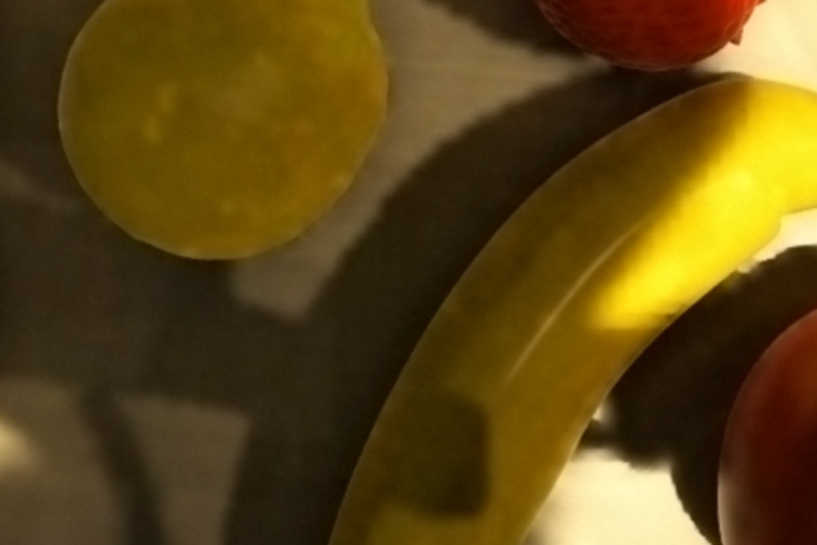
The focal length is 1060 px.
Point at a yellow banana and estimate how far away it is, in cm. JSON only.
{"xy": [664, 241], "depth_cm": 18.8}
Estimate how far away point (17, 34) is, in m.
0.219
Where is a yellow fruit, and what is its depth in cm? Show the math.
Position in the image: (182, 152)
Edges: (75, 38), (364, 157)
Apparent span = √((364 - 75)² + (157 - 38)²) = 313 px
Actual span ≈ 5.1 cm
Depth = focal length × actual span / apparent span = 1060 × 5.1 / 313 = 17.3 cm
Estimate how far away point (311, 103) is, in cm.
17.3
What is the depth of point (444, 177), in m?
0.222
